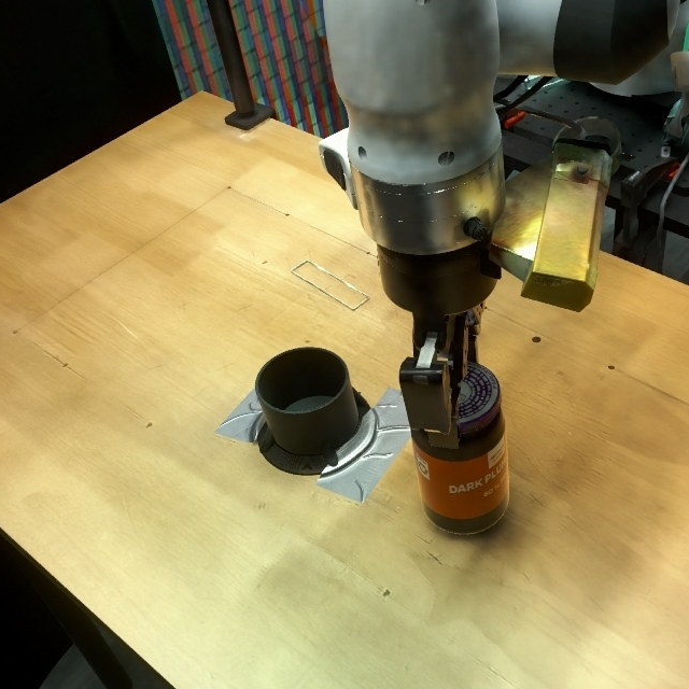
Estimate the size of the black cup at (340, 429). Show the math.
True span: about 13.6 cm
Opposite edges: (255, 382), (393, 459)
Span in the image = sqrt((393 - 255)^2 + (459 - 382)^2) = 158 px
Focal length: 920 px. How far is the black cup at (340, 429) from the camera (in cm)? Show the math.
Depth = focal length * true span / span in the image = 920 * 13.6 / 158 = 79.2 cm
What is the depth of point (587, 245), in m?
0.512
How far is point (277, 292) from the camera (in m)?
0.965
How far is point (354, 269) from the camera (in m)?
0.982
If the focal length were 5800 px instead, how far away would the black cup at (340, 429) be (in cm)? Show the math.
Depth = focal length * true span / span in the image = 5800 * 13.6 / 158 = 499.2 cm
